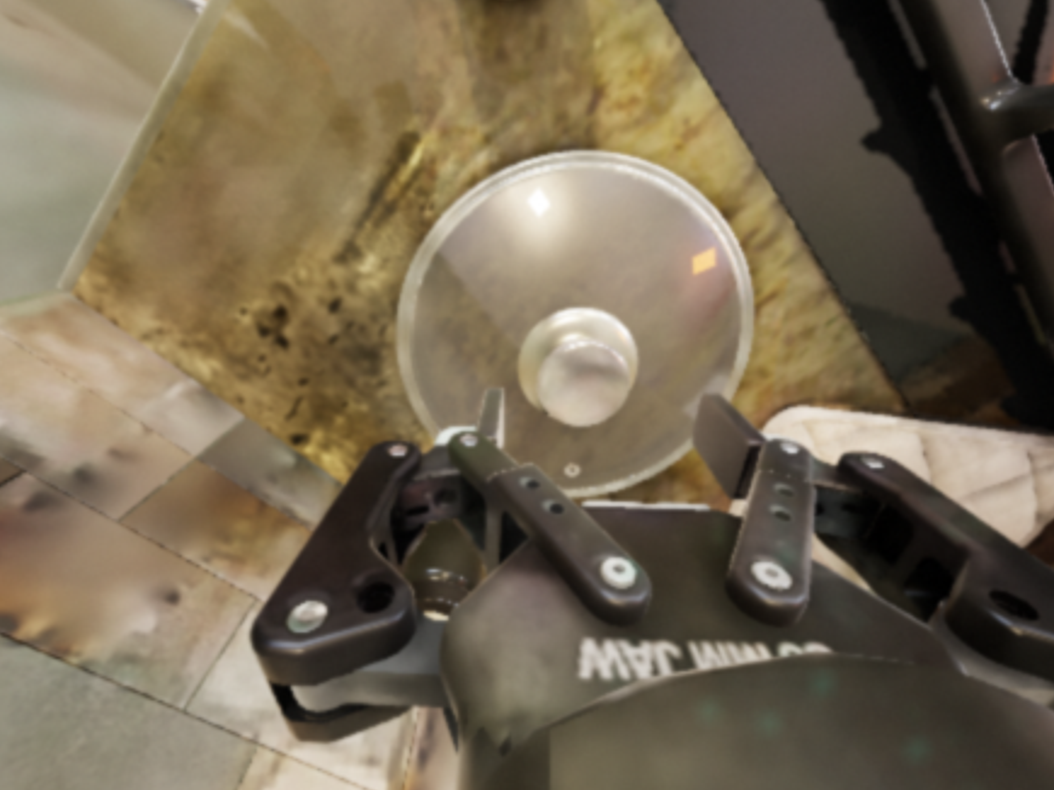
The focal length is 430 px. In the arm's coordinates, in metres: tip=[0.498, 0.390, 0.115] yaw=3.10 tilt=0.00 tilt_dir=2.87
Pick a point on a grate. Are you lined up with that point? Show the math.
Grate: at (936, 13)
Spot straight below the gripper: (582, 378)
Error right in the picture ≈ 0.124 m
Error up in the picture ≈ 0.137 m
Picture right, in the arm's axes = (cos(yaw), sin(yaw)) = (cos(3.10), sin(3.10)) = (-0.999, 0.042)
Picture up, in the arm's axes = (-sin(yaw), cos(yaw)) = (-0.042, -0.999)
Move = error right × picture right + error up × picture up = 0.124 × (-0.999, 0.042) + 0.137 × (-0.042, -0.999) = (-0.130, -0.132) m
Goal = tip + move = (0.498, 0.390) + (-0.130, -0.132) = (0.368, 0.258) m
Distance to move = √((-0.130)² + (-0.132)²) = 0.185 m
Lined up (within 0.02 m)? 0.185 ≥ 0.02, so no
